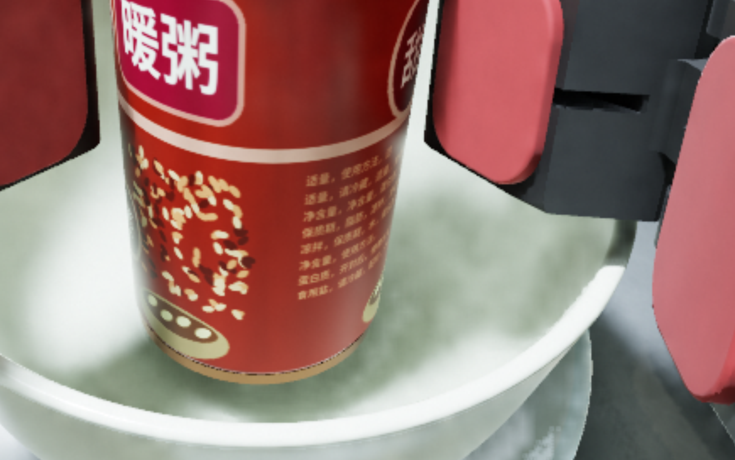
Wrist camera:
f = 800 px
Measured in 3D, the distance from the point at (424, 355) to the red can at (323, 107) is 8.8 cm.
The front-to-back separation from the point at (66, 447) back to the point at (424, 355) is 8.2 cm.
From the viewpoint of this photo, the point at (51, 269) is 20.0 cm away.
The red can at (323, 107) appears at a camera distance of 13.5 cm.
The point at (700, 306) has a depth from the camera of 8.6 cm.
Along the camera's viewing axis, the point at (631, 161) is 13.0 cm out.
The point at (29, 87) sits 12.3 cm from the camera.
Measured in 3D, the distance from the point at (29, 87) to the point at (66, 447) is 5.8 cm.
